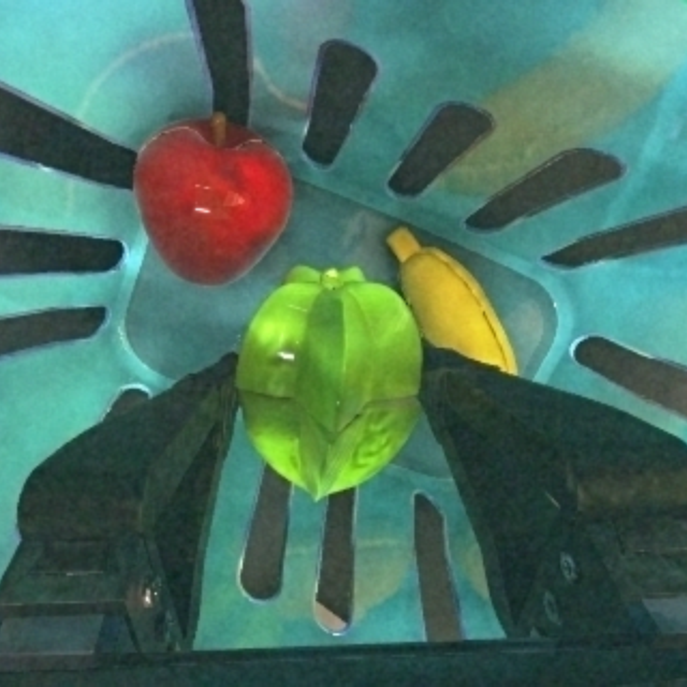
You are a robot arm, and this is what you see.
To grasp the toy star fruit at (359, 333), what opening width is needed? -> 48 millimetres
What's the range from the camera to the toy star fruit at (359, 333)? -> 120 millimetres
